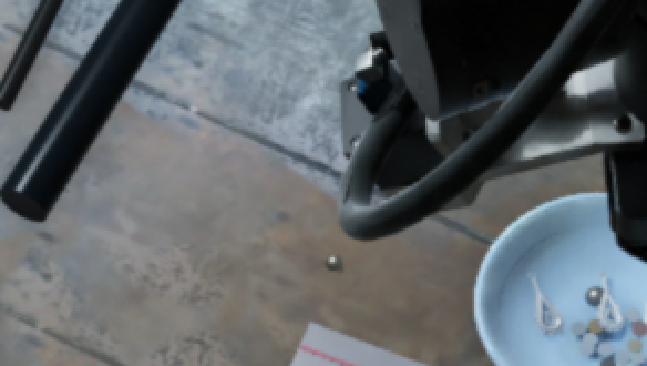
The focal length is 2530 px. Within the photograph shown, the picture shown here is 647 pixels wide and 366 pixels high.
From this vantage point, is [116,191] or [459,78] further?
[116,191]

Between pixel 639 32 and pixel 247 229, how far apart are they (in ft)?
0.858

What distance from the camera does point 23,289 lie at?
95.9 cm

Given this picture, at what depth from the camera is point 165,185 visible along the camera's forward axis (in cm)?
97.9

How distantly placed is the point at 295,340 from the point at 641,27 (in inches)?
9.71

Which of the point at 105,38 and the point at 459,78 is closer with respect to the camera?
the point at 459,78

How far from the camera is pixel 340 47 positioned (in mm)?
1007

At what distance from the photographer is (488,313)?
2.986 ft

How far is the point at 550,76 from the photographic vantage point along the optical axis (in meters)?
0.610

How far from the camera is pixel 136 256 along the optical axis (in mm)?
963

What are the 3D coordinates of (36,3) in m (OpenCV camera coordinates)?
(-0.117, -0.073, 1.031)

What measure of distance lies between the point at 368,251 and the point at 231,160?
0.225 feet

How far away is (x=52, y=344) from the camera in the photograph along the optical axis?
3.102 feet

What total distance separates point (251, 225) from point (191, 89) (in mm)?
68

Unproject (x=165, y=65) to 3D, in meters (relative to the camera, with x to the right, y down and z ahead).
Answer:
(-0.063, -0.047, 1.009)

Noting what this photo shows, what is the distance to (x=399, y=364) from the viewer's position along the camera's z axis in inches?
36.48

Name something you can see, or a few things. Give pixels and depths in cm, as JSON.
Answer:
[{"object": "thick black cylinder", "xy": [134, 27], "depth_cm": 99.5}]
